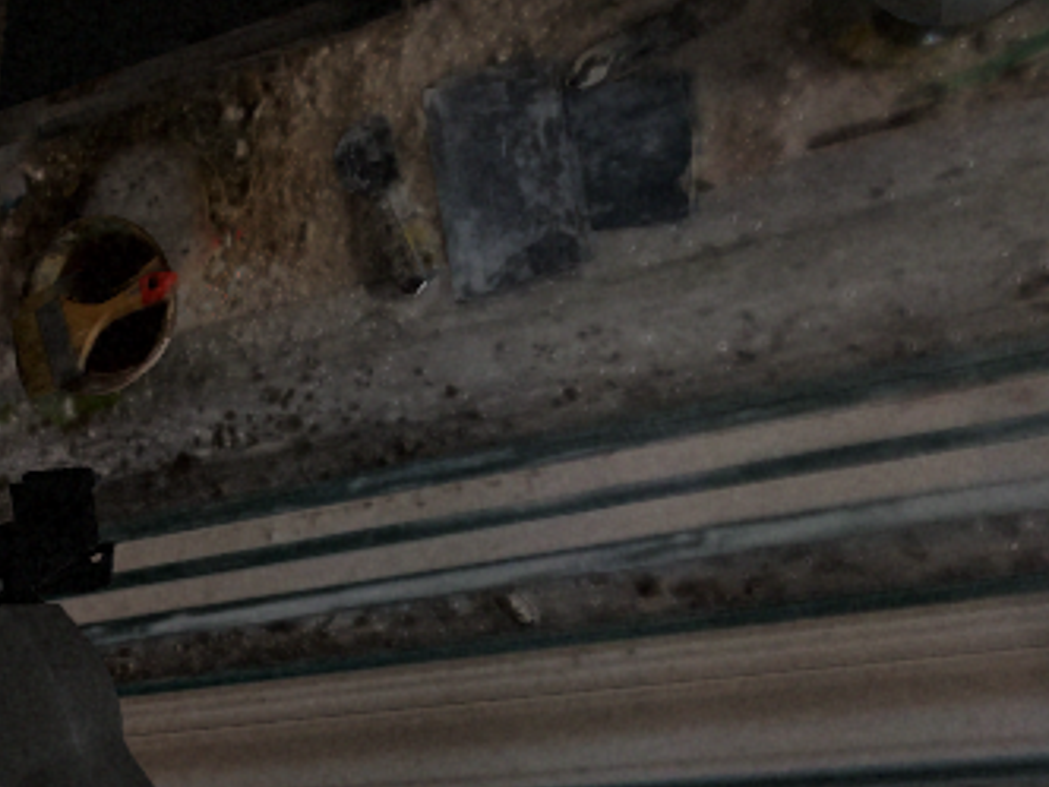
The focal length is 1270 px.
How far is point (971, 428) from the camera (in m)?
1.04
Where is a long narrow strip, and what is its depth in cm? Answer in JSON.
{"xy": [317, 548], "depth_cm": 127.6}
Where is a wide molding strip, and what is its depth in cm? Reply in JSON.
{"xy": [782, 725], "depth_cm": 107.1}
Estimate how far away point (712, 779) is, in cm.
108.6
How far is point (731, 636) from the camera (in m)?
1.09
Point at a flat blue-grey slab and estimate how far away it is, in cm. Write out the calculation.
Pixel: (488, 137)
Endpoints: (489, 82), (520, 280)
Size in pixels = √((520 − 489)² + (280 − 82)²) = 200 px
Actual size ≈ 20.3 cm
Depth = focal length × actual size ÷ size in pixels = 1270 × 20.3 ÷ 200 = 128.9 cm
